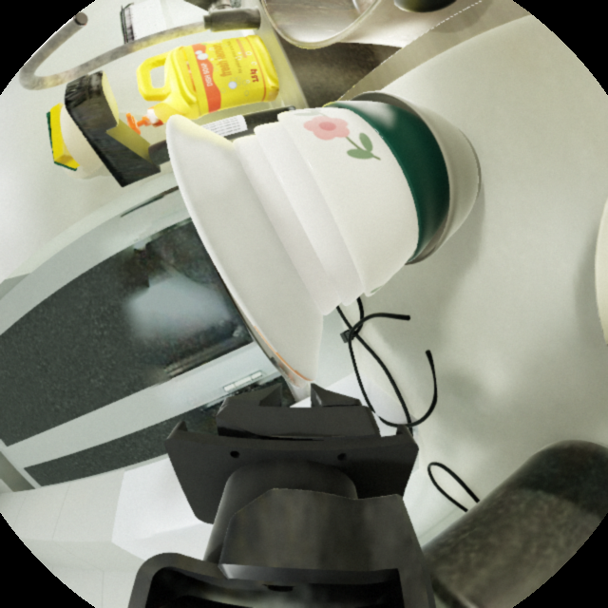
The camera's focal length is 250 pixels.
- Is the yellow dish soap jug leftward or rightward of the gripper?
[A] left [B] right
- A
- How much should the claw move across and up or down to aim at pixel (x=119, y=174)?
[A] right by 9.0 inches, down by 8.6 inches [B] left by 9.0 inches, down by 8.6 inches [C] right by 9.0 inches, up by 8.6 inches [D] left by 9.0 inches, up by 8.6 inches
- D
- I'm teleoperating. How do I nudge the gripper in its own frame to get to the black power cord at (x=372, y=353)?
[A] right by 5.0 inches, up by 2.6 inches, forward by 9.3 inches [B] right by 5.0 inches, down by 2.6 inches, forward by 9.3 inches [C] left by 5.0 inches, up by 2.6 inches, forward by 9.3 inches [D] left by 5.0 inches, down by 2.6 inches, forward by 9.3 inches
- B
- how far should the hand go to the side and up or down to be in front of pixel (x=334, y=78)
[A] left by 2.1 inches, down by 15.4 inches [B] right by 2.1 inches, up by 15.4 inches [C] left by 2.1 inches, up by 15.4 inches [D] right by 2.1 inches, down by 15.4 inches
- B
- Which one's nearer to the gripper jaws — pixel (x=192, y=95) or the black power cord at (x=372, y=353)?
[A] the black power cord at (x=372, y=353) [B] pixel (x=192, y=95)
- A
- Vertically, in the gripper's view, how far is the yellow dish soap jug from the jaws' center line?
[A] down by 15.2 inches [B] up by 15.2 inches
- B
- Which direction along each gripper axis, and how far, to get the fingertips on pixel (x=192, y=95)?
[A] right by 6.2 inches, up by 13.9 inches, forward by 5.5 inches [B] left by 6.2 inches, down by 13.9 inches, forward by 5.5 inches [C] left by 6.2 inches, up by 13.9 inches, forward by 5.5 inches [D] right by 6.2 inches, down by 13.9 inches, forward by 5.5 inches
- C
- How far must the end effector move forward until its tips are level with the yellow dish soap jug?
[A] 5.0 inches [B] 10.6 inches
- A
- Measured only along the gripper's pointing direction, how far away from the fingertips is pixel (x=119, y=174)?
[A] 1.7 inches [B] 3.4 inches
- B
